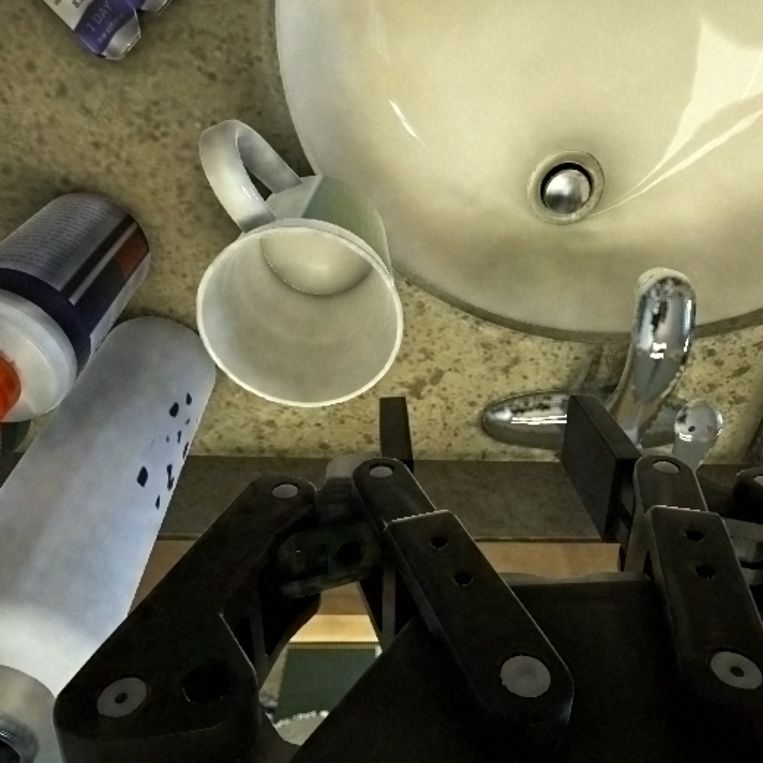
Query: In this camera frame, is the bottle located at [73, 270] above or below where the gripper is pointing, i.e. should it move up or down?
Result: up
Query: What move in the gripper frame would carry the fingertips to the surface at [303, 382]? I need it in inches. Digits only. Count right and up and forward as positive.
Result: (-2.6, -1.8, +5.7)
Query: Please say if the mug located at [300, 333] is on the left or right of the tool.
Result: left
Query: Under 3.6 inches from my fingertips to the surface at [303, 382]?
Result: No
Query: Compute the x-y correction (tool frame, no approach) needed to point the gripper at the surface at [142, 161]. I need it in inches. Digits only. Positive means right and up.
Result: (-6.0, +2.1)
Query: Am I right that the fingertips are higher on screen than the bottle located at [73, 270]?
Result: No
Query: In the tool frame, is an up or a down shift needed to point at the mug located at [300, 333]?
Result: down
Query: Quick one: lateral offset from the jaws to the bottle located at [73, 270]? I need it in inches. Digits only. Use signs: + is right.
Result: -6.6
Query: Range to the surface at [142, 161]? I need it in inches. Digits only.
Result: 13.7
